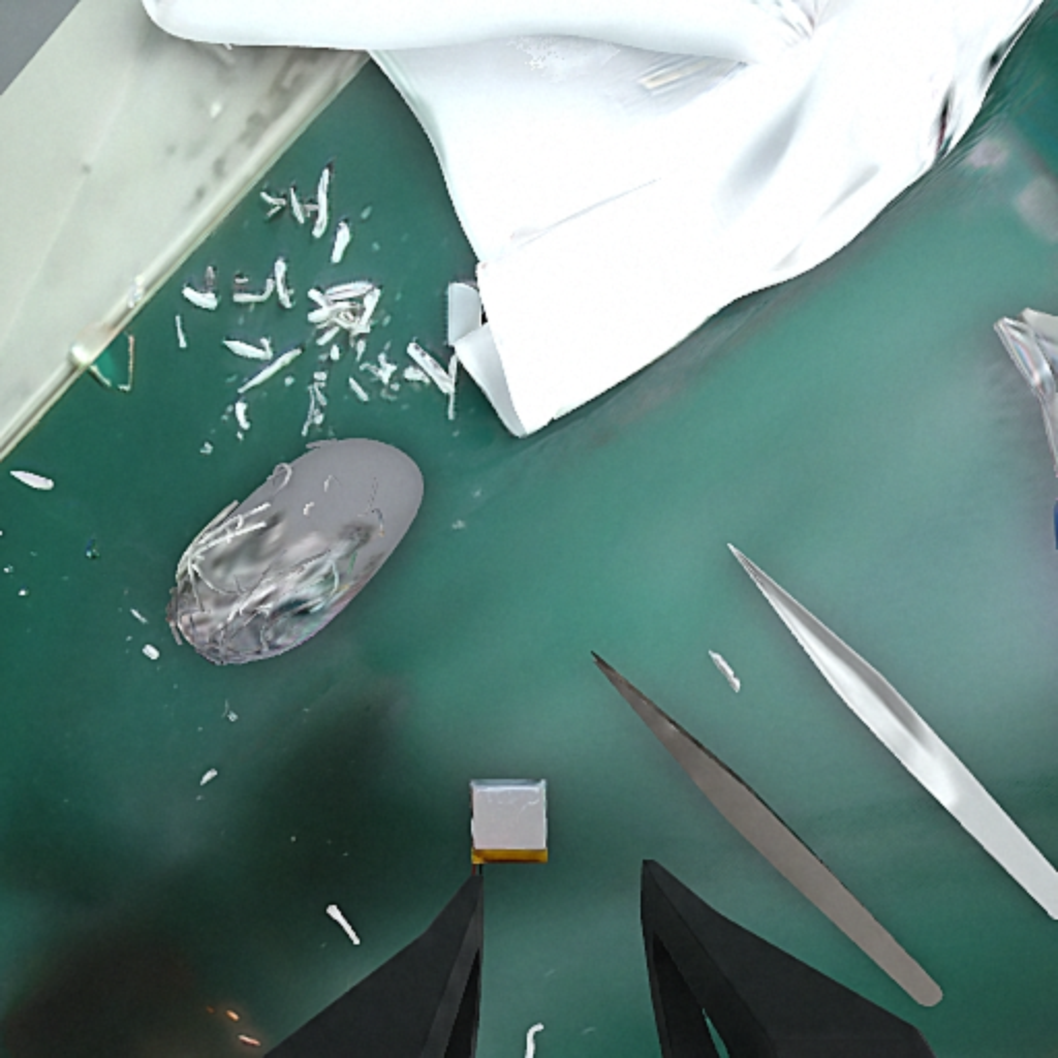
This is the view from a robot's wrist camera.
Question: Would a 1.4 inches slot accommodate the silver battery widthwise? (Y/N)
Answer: Y.

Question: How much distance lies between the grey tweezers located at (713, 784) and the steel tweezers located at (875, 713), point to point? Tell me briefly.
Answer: Just about 1.6 inches.

